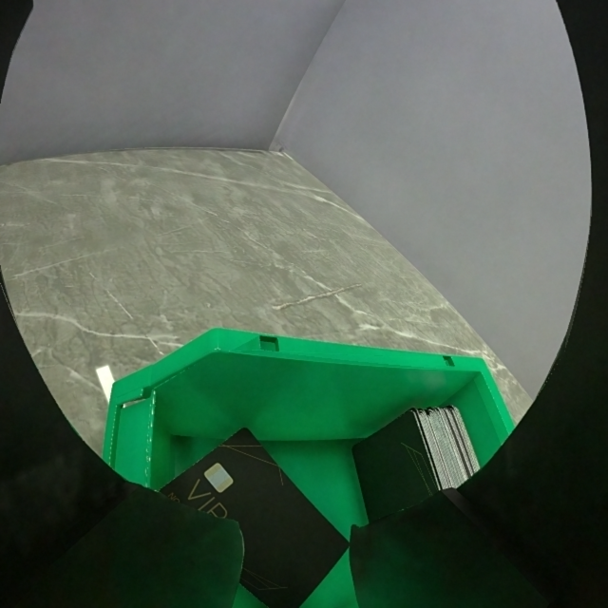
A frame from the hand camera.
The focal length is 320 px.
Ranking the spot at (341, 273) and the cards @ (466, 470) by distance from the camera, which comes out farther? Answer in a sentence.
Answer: I think the spot at (341, 273).
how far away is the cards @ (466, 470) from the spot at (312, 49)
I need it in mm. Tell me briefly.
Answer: roughly 543 mm
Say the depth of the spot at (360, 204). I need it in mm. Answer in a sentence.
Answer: It's roughly 414 mm from the lens.
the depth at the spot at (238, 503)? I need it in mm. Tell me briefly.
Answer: Roughly 117 mm.
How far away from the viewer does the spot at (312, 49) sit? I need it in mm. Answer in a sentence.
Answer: The depth is 379 mm.
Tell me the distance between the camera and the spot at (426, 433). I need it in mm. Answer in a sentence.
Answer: I'd estimate 131 mm.
